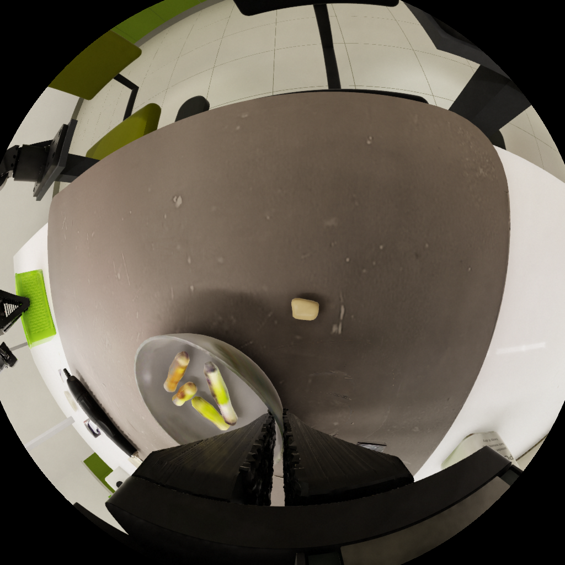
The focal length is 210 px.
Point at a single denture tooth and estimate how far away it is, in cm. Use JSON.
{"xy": [300, 309], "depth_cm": 8.4}
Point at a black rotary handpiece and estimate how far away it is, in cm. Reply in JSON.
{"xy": [97, 417], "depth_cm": 17.4}
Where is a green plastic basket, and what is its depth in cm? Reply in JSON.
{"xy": [48, 328], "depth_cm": 20.8}
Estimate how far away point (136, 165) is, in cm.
10.4
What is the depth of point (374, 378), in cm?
8.5
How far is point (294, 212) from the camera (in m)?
0.084
